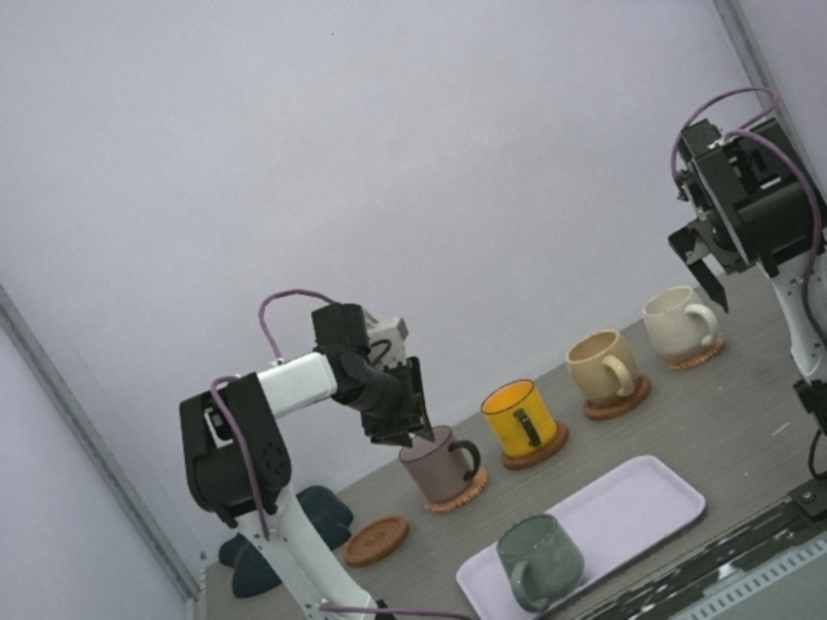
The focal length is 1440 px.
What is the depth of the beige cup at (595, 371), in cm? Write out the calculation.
Actual size ≈ 9.6 cm
Opposite edges: (573, 383), (633, 353)
Apparent size = √((633 − 573)² + (383 − 353)²) = 67 px
Distance = focal length × actual size / apparent size = 1440 × 9.6 / 67 = 206.3 cm
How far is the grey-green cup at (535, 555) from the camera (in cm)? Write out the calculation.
Actual size ≈ 10.9 cm
Opposite edges: (515, 523), (562, 597)
Apparent size = √((562 − 515)² + (597 − 523)²) = 88 px
Distance = focal length × actual size / apparent size = 1440 × 10.9 / 88 = 178.4 cm
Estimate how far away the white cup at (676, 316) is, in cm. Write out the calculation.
Actual size ≈ 11.2 cm
Opposite edges: (664, 290), (696, 355)
Apparent size = √((696 − 664)² + (355 − 290)²) = 72 px
Distance = focal length × actual size / apparent size = 1440 × 11.2 / 72 = 224.0 cm
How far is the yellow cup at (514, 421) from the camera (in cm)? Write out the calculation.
Actual size ≈ 8.3 cm
Opposite edges: (494, 432), (545, 406)
Apparent size = √((545 − 494)² + (432 − 406)²) = 57 px
Distance = focal length × actual size / apparent size = 1440 × 8.3 / 57 = 209.7 cm
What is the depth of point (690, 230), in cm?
184.3
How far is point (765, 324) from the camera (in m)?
2.10
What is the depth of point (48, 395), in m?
2.25
